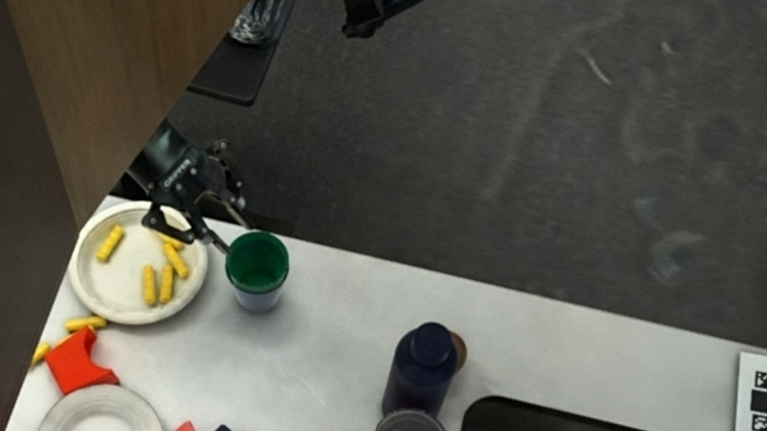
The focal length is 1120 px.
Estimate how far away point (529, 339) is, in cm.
147.0
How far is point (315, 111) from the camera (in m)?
2.646
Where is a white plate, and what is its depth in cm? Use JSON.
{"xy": [141, 248], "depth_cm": 149.5}
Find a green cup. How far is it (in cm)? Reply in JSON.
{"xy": [264, 259], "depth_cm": 144.9}
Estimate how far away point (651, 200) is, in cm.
258.4
